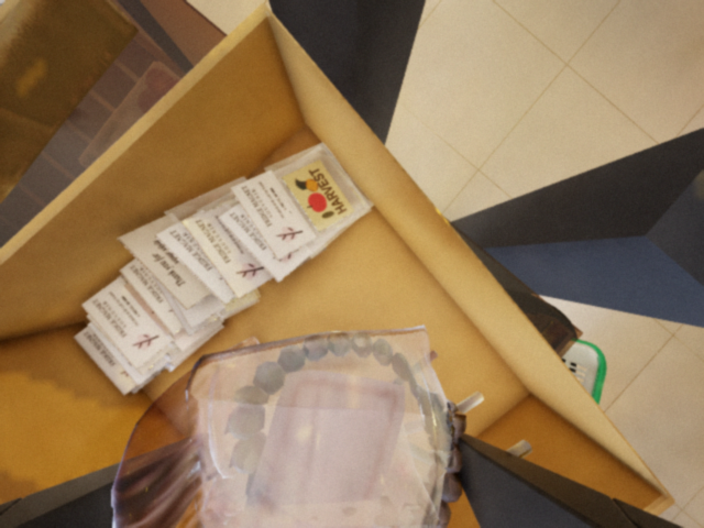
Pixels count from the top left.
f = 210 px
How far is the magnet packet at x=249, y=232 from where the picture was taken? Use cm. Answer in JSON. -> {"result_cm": 15}
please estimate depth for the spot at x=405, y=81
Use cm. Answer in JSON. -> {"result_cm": 97}
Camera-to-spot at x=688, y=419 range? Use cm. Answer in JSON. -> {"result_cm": 101}
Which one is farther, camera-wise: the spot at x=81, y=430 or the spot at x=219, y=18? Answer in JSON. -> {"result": "spot at x=219, y=18"}
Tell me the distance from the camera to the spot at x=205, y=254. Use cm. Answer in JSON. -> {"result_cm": 14}
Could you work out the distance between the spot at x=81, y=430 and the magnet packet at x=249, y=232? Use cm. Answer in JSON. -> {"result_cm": 17}
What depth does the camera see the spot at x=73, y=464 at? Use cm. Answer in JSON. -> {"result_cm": 13}
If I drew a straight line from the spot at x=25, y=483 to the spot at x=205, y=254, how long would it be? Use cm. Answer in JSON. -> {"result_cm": 15}
